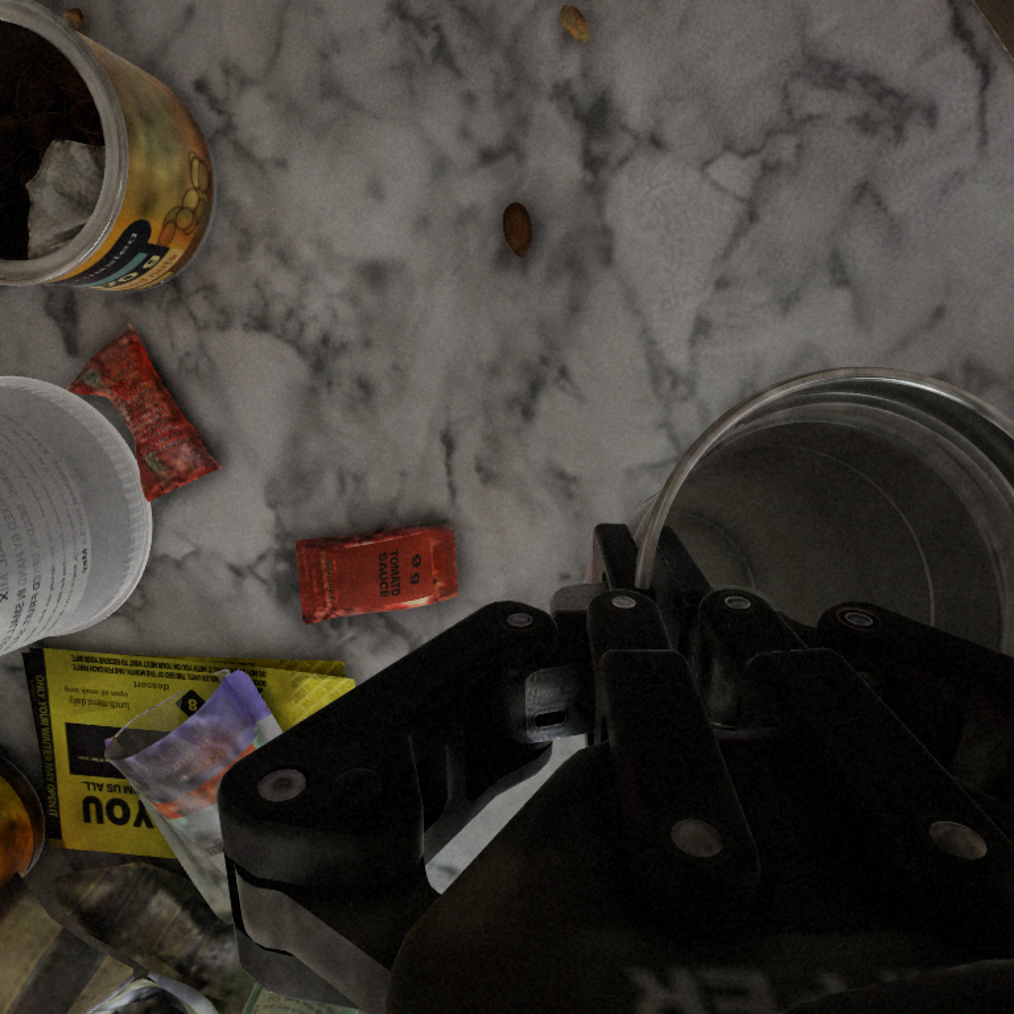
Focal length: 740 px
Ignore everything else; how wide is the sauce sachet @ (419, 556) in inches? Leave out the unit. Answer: 1.3
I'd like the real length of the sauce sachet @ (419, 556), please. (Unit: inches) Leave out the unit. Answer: 2.7
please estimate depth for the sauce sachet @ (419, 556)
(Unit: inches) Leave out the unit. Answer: 11.9
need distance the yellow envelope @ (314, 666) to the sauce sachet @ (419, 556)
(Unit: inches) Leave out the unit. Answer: 2.9
